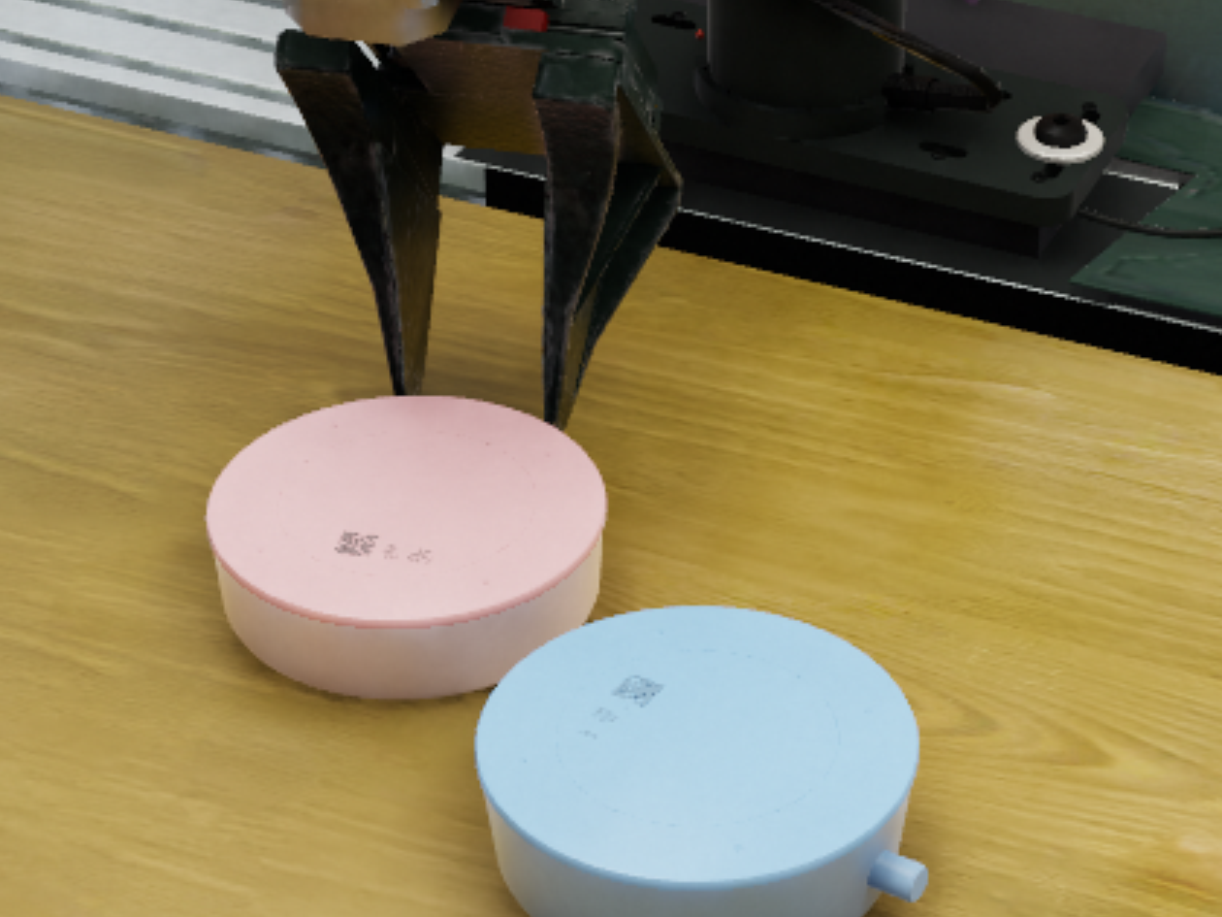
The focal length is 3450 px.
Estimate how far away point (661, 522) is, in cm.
94.9
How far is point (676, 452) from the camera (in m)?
0.977
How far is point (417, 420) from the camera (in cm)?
93.3
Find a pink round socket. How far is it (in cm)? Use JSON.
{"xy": [466, 502], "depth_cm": 90.3}
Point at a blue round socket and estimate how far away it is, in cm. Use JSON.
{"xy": [653, 842], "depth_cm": 78.7}
